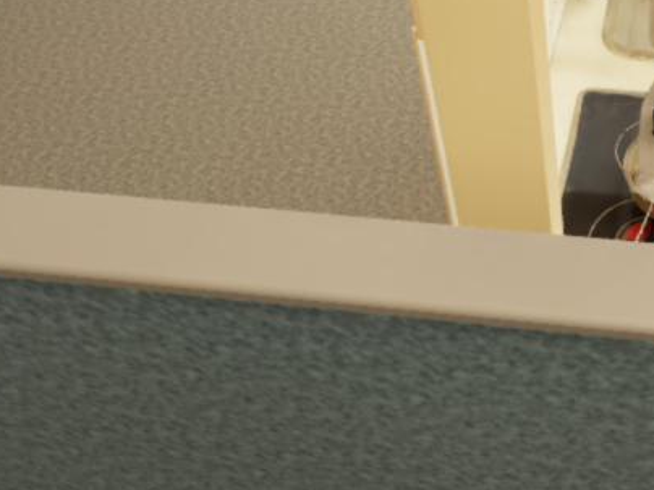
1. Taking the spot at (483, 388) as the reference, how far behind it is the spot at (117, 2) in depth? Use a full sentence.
Taking the spot at (483, 388) as the reference, the spot at (117, 2) is farther away by 203.0 centimetres.
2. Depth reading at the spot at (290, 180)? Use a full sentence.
Seen from the camera, the spot at (290, 180) lies at a depth of 199.1 centimetres.
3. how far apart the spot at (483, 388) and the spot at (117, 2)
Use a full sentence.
The real-world distance between the spot at (483, 388) and the spot at (117, 2) is approximately 218.1 centimetres.
